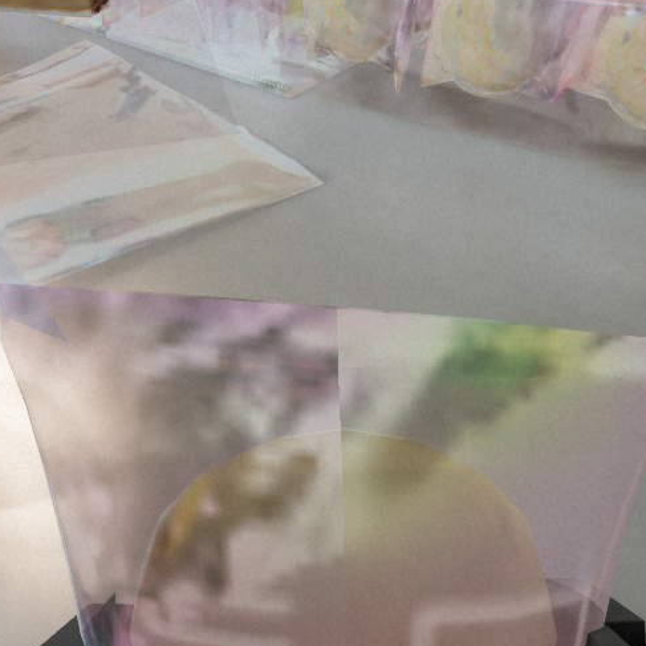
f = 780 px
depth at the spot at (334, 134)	38.0 cm
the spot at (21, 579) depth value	18.8 cm
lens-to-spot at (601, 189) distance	32.2 cm
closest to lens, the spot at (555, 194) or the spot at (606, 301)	The spot at (606, 301)
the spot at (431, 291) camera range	27.1 cm
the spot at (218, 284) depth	28.1 cm
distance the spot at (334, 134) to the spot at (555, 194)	11.5 cm
